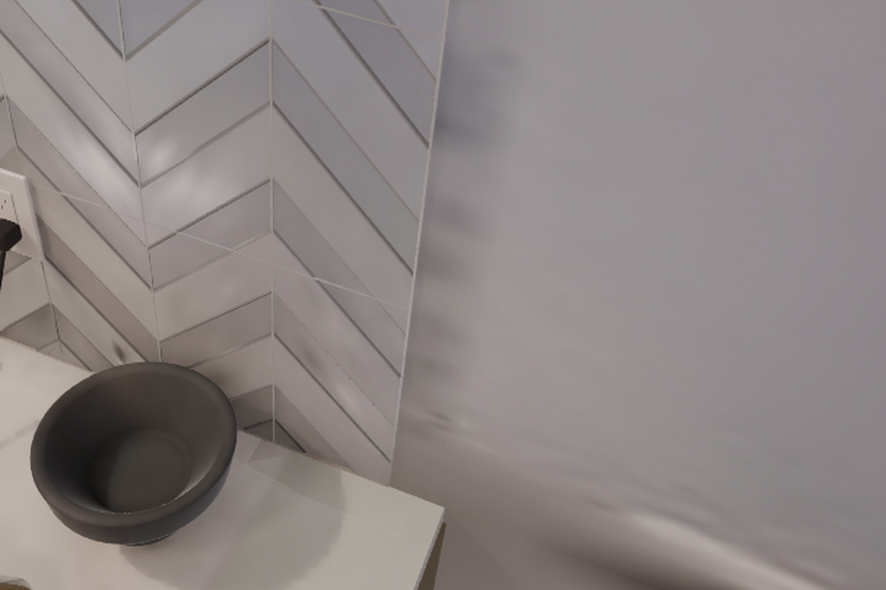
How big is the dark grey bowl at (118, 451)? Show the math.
Real size ≈ 20.4 cm
Opposite edges: (51, 508), (223, 392)
Size in pixels = √((223 - 51)² + (508 - 392)²) = 207 px
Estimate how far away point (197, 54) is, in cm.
80.8
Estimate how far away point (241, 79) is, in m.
0.81
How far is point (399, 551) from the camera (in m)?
1.02
